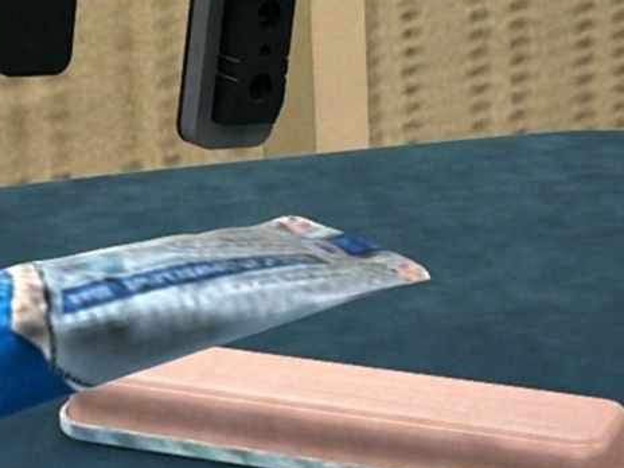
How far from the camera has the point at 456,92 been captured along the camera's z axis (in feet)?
5.59

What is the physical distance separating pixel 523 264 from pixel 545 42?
594 mm

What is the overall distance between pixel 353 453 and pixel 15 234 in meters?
0.27

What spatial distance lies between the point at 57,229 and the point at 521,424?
0.989ft

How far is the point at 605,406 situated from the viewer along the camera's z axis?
952 mm

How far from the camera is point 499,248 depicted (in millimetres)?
1144

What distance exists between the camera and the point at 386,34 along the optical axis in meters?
1.68

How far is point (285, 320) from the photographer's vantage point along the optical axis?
682 mm

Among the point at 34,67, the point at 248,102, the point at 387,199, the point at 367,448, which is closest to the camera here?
the point at 248,102

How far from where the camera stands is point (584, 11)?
1.71 meters

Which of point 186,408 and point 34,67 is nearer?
point 34,67

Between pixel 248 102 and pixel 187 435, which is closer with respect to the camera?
pixel 248 102

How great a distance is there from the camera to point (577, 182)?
1209 mm

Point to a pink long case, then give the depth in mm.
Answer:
(245, 387), 976 mm

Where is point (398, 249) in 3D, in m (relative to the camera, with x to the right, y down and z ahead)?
(0.034, 0.006, 1.147)

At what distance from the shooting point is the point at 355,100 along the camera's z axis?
5.537 feet

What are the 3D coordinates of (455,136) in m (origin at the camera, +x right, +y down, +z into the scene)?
(0.084, -0.057, 1.713)

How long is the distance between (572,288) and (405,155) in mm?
164
